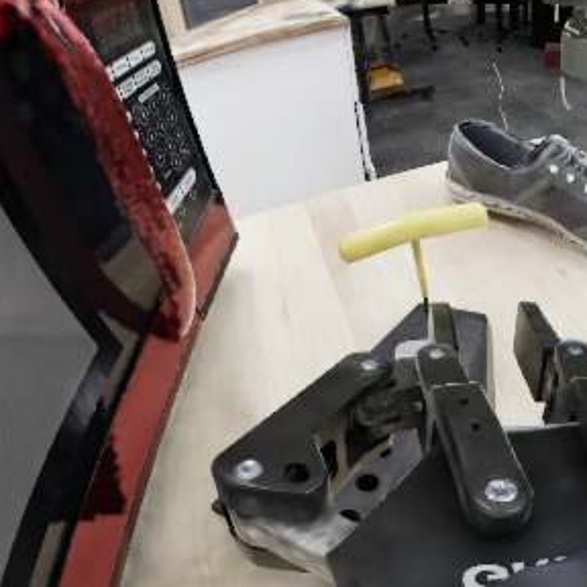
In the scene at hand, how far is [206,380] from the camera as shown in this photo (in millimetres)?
332

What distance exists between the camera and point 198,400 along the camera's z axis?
320mm

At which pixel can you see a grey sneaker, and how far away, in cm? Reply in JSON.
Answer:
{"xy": [553, 200], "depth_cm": 30.9}

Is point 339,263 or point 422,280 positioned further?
point 339,263

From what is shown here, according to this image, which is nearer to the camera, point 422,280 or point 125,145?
point 125,145

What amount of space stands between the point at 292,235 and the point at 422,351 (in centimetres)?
32.3

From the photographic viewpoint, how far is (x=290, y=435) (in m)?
0.09

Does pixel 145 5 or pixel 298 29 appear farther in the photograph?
pixel 298 29

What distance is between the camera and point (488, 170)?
0.35 metres

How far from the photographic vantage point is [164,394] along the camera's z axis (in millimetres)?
278

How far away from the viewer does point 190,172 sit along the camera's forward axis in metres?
0.33

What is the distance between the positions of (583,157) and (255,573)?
37.5 cm

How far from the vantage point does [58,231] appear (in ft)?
0.69

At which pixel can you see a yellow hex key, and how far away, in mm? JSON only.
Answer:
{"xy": [369, 235], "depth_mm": 220}

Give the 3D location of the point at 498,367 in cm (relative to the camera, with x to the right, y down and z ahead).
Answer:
(13.0, 5.1, 27.1)

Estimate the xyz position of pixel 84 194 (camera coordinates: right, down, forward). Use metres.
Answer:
(-0.117, -0.049, 0.230)

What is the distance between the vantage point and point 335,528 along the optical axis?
0.08 metres

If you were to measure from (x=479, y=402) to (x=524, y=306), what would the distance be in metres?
0.07

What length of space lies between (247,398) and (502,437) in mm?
248
